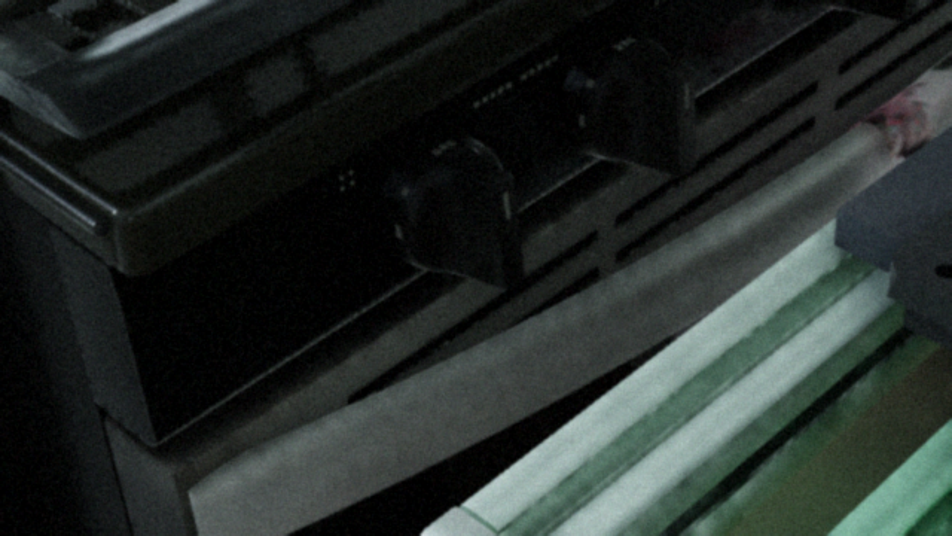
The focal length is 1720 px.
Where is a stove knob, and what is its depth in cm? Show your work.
Pixel: (449, 218)
Opposite edges: (383, 184), (518, 220)
Span in pixels = √((518 - 383)² + (220 - 184)²) = 140 px
Physical span ≈ 5.0 cm
Distance from the camera = focal length · physical span / span in pixels = 1720 · 5.0 / 140 = 61.4 cm
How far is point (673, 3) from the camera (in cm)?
69.7
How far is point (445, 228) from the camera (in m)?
0.621
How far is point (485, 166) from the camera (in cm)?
60.5
